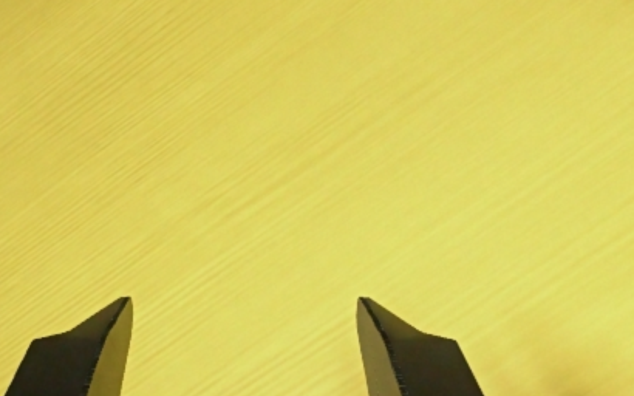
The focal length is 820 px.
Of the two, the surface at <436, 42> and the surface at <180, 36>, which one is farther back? The surface at <180, 36> is further away.
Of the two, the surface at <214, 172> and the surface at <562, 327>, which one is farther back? The surface at <214, 172> is further away.
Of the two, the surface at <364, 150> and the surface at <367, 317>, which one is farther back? The surface at <364, 150> is further away.
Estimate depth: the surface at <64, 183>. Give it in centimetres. Maybe 41.4 cm.
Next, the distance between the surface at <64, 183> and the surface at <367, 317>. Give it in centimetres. Straight line: 28.7 cm.
